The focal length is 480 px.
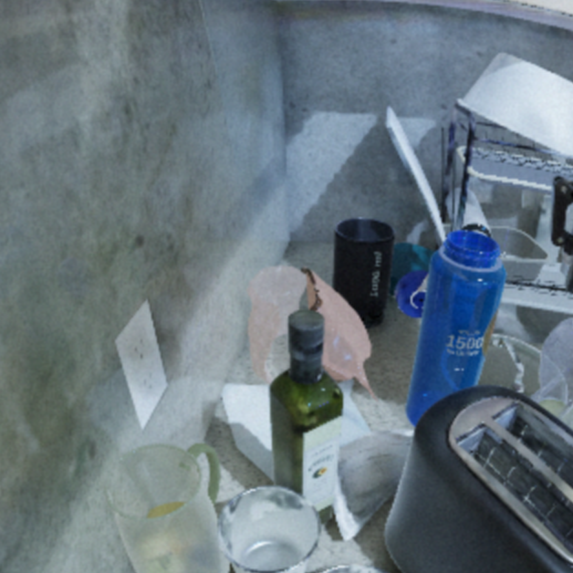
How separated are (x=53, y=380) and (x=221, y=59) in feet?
1.645

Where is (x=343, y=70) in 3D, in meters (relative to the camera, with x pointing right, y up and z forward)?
(0.128, 0.477, 0.981)

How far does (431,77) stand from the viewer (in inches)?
37.44

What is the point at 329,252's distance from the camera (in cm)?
114.1

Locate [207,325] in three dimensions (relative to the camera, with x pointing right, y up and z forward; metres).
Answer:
(-0.104, -0.051, 0.624)

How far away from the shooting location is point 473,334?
52.8 cm

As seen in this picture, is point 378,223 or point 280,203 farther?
point 280,203

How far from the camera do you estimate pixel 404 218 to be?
1.121 meters

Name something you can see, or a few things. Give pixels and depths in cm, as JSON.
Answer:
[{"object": "black bread toaster", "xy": [484, 486], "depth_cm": 32.6}, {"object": "blue water bottle", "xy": [447, 302], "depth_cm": 52.2}, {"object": "pink bag", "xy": [269, 305], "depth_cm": 71.1}, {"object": "black dish rack", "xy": [486, 168], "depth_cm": 89.0}, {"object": "small round container", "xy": [278, 559], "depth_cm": 46.0}]

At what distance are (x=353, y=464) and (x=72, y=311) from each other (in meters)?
0.364

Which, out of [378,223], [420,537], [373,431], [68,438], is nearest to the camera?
[68,438]

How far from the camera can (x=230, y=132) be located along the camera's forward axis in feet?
2.232

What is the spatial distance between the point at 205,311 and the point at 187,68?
1.000ft

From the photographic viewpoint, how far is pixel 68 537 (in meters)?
0.303

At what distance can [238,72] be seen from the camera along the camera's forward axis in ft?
2.282

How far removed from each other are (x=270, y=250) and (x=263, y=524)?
61.9 cm

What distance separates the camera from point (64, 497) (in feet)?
0.999

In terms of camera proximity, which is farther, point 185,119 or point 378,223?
point 378,223
